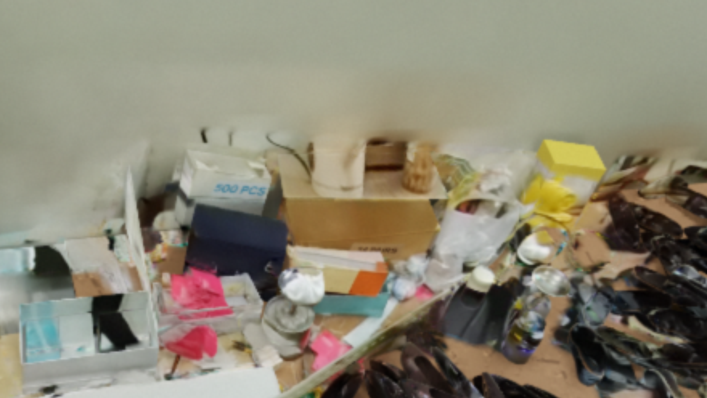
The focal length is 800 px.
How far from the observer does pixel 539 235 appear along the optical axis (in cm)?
268.8

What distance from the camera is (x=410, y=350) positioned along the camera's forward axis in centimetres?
213.0

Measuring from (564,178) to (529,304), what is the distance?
52.6cm

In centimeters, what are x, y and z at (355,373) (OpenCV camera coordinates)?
(0.7, 44.8, 205.0)

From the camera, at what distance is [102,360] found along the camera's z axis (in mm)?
1871

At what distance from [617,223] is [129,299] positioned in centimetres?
179.7

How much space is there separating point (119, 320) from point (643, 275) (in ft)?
5.75

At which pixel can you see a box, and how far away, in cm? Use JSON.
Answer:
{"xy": [31, 377], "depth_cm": 183.0}

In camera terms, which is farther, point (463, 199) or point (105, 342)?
point (463, 199)

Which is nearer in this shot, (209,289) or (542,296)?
(209,289)

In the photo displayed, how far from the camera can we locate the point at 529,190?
8.796 ft

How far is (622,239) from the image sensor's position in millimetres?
2912

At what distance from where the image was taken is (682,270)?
2622 mm

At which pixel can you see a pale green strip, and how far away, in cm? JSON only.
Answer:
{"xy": [359, 353], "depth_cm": 214.6}

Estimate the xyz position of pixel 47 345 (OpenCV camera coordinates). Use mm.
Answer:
(-713, 344, 1903)

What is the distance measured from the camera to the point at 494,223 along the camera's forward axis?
8.276 feet

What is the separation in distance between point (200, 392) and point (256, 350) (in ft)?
0.75

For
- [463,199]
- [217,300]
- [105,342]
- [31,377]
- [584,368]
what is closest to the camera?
[31,377]

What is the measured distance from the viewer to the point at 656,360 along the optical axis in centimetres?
240.0
